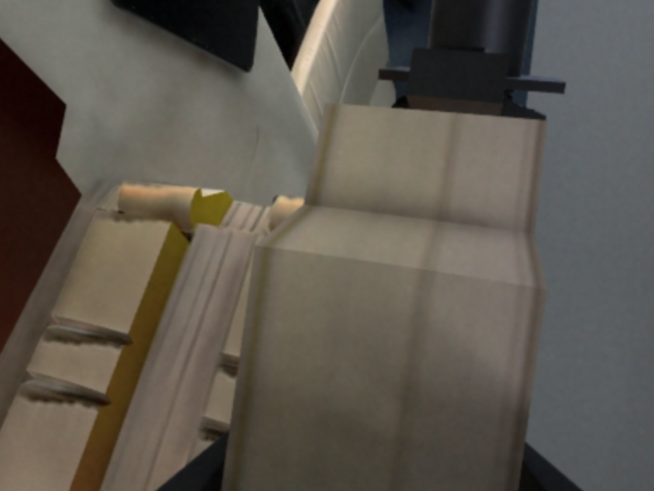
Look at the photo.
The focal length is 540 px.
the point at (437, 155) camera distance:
10.2 cm
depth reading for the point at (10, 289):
22.3 cm
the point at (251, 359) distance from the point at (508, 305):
4.0 cm
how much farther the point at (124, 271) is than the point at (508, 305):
17.9 cm
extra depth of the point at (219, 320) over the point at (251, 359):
16.8 cm
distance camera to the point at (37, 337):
26.4 cm
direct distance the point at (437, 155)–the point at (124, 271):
19.2 cm
